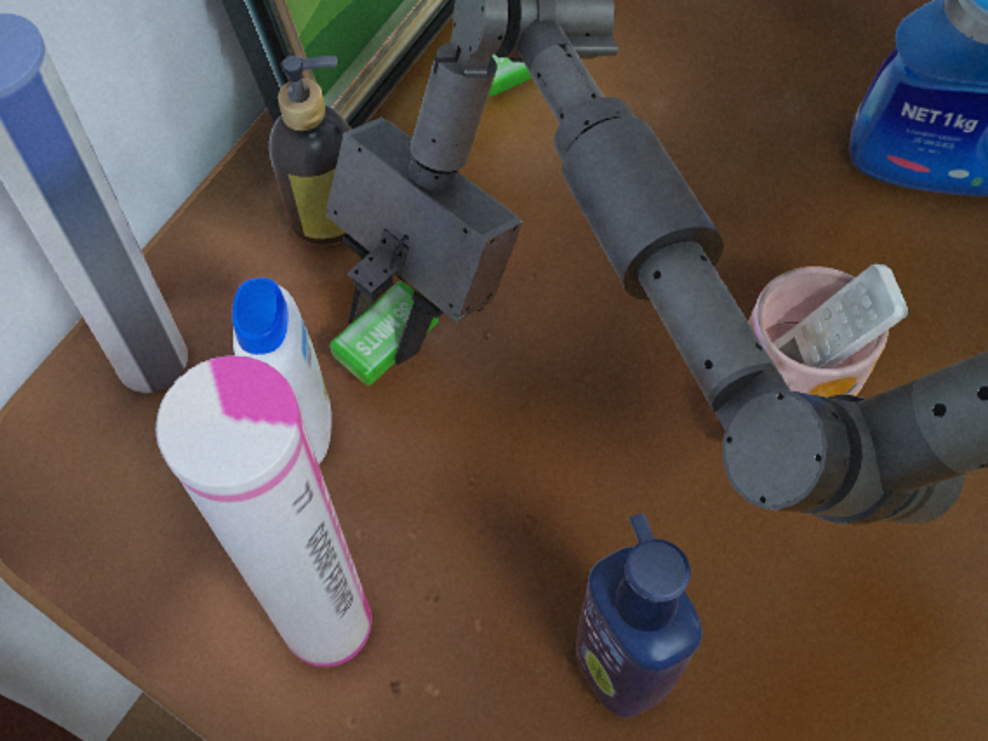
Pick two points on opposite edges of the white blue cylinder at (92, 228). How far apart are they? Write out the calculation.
Physical size ≈ 6.3 cm
Endpoints: (45, 252), (123, 214)
Size in pixels = √((123 - 45)² + (252 - 214)²) = 87 px
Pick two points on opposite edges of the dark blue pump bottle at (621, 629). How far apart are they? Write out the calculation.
Physical size ≈ 8.7 cm
Endpoints: (584, 597), (679, 679)
Size in pixels = √((679 - 584)² + (679 - 597)²) = 125 px
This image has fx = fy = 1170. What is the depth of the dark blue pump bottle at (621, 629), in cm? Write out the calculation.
Depth = focal length × physical size / size in pixels = 1170 × 8.7 / 125 = 81.4 cm
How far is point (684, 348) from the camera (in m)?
0.616
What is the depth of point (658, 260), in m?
0.638
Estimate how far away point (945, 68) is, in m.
0.920
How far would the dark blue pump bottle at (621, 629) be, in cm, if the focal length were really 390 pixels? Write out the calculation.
Depth = focal length × physical size / size in pixels = 390 × 8.7 / 125 = 27.1 cm
